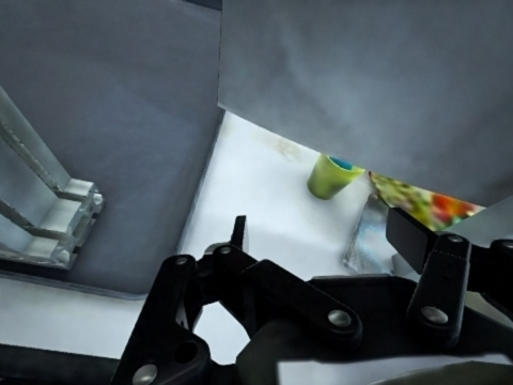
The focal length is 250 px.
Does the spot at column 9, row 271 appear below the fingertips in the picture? yes
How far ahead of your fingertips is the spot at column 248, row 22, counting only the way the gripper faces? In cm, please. 5.6 centimetres
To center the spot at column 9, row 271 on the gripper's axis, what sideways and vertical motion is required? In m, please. left 0.266 metres and down 0.073 metres
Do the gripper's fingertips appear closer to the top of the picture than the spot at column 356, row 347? yes
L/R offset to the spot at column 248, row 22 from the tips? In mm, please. left 44 millimetres
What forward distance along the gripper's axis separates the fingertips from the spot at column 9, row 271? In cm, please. 4.0 centimetres
